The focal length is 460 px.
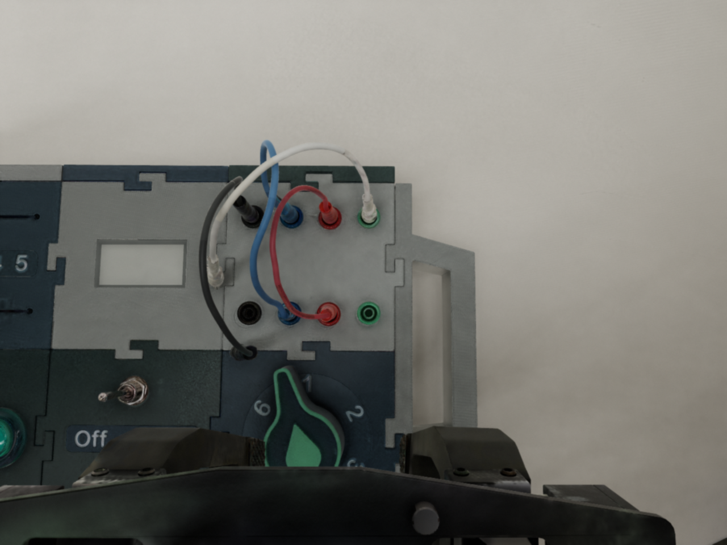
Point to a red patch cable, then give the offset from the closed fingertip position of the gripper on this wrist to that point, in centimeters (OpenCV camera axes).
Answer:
(276, 277), offset (-2.3, -7.2, -0.3)

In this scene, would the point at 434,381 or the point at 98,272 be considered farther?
the point at 434,381

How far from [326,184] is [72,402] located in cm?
19.3

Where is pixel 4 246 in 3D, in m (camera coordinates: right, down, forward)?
(-0.213, -0.015, 0.270)

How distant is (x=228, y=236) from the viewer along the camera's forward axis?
27.1 cm

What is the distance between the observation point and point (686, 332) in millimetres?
345

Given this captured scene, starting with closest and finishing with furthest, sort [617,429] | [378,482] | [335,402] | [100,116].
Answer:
1. [378,482]
2. [335,402]
3. [617,429]
4. [100,116]

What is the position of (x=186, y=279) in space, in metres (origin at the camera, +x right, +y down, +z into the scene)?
(-0.104, 0.004, 0.268)

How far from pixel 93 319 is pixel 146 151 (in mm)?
155

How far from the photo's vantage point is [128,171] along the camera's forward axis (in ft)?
0.90

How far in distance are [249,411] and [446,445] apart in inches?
6.59

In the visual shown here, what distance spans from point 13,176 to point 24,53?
163 mm

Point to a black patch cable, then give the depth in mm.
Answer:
(209, 221), 180 mm

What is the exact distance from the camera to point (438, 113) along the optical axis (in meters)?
0.36

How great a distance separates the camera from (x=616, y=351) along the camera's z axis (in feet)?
1.13

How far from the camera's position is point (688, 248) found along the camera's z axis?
0.35 metres

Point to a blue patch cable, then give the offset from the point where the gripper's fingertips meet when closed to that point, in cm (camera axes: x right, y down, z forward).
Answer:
(272, 198), offset (-2.2, -10.4, -1.3)

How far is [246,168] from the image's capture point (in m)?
0.27

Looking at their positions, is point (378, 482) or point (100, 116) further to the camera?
point (100, 116)

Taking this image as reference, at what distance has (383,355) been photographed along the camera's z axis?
264mm
